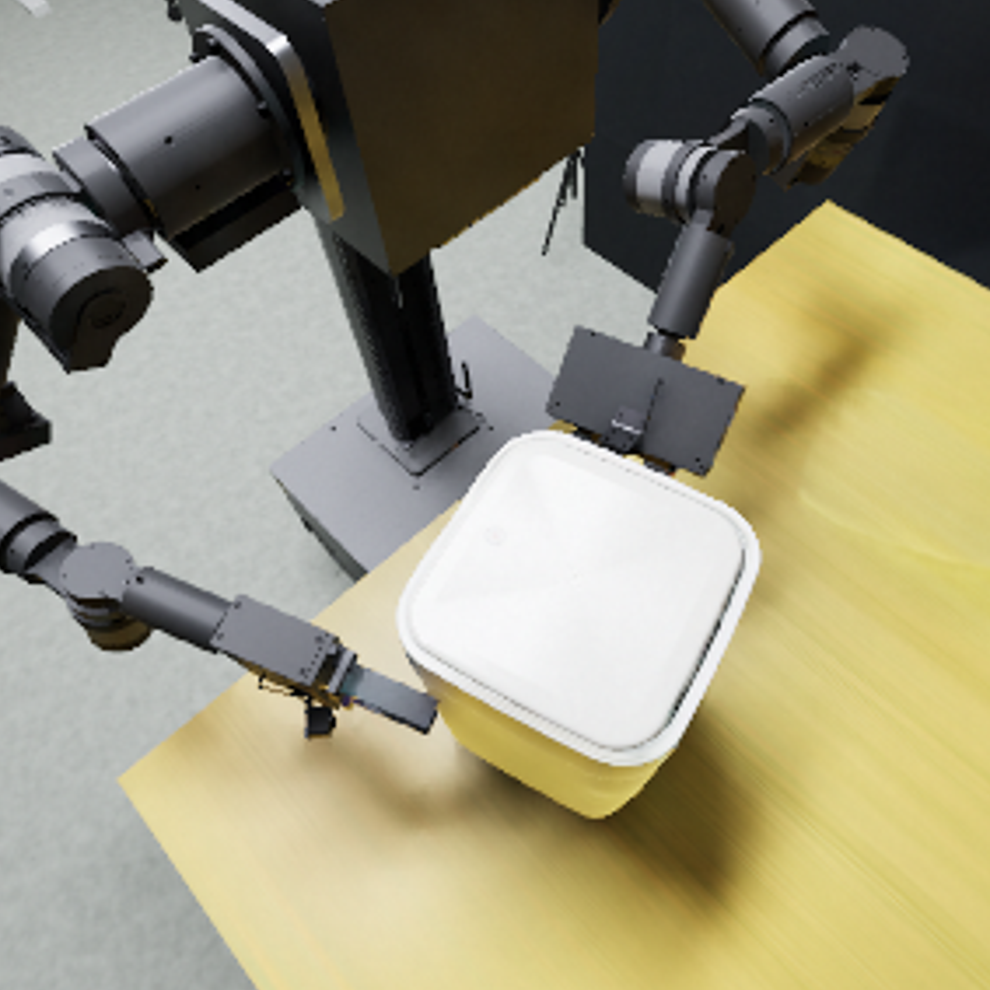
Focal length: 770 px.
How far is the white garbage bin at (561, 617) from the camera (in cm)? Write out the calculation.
True size ≈ 21.6 cm
Edge pixels: (437, 539), (706, 689)
Size in the image = √((706 − 437)² + (689 − 539)²) = 308 px
Depth = focal length × true size ÷ size in the image = 770 × 21.6 ÷ 308 = 54.0 cm
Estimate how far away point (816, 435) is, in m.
0.95
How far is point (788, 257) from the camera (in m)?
1.09
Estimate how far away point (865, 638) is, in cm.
82.7
